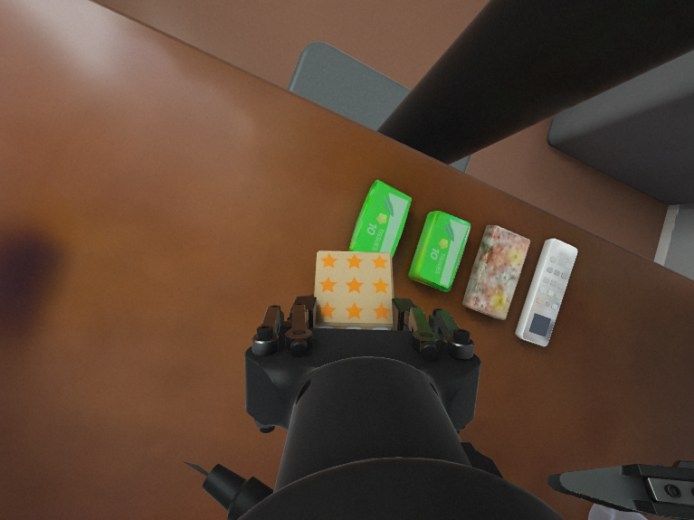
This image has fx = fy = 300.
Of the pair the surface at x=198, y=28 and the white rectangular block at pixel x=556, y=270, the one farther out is the surface at x=198, y=28.
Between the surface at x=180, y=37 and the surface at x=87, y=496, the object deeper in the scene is the surface at x=180, y=37.
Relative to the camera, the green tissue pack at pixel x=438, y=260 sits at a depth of 332mm.
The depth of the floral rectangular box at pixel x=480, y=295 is 348mm.
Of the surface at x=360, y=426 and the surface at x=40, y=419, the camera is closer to the surface at x=360, y=426.
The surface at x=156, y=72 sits 281mm from the camera.
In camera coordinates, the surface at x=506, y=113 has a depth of 300mm.
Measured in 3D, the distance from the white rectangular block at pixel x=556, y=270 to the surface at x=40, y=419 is 561mm.
